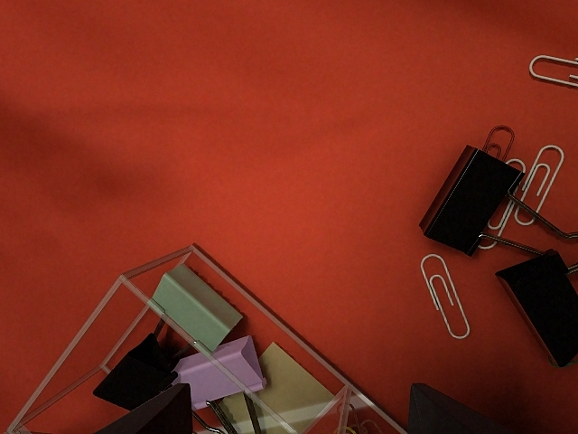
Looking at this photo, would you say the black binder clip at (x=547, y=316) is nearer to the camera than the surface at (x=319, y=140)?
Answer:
yes
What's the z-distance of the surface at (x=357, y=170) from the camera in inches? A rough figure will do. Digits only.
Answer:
6
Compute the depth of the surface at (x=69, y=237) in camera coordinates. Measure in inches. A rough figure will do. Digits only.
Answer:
7
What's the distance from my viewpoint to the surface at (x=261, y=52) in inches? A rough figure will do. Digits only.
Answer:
6
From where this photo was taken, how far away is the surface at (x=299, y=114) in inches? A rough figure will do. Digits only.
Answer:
6
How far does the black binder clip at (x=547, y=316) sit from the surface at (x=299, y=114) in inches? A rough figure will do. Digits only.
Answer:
4
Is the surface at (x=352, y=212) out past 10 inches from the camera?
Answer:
no
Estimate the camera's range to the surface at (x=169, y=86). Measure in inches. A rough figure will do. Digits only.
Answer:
6
